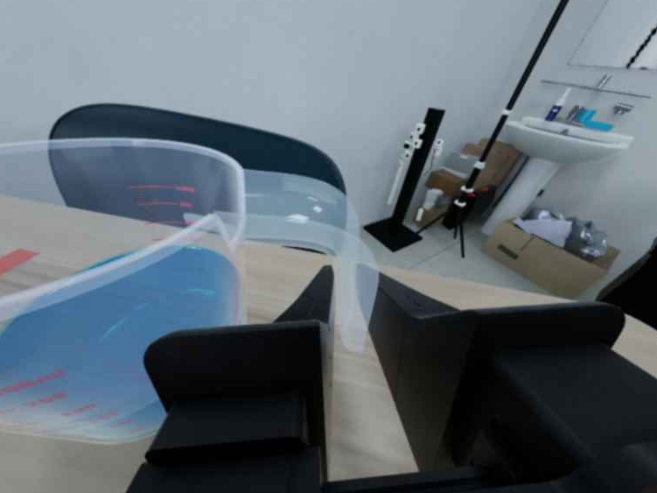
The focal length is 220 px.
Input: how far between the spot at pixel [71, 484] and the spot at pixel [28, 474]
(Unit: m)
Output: Roughly 0.019 metres.
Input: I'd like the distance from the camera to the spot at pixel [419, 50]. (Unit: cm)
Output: 104.8 centimetres from the camera.
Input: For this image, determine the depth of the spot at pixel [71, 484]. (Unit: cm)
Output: 9.0 centimetres, roughly.
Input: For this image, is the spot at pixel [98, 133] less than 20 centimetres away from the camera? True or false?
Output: false
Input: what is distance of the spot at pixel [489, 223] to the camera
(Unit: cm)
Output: 166.2 centimetres or so.
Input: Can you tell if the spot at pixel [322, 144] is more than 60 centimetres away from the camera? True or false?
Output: true
